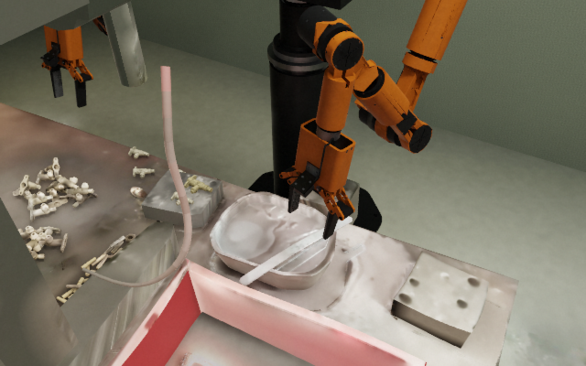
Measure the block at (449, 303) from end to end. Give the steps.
Physical span ~ 13.9 cm
Edges: (405, 281), (479, 318)
Span in the image = sqrt((479 - 405)**2 + (318 - 281)**2) = 83 px
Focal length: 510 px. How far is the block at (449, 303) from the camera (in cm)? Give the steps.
Distance = focal length * physical span / span in the image = 510 * 13.9 / 83 = 85.4 cm
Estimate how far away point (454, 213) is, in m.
2.25
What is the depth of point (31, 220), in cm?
110.4
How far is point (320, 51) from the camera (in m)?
0.68
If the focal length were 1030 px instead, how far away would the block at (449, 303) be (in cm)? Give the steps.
Distance = focal length * physical span / span in the image = 1030 * 13.9 / 83 = 172.5 cm
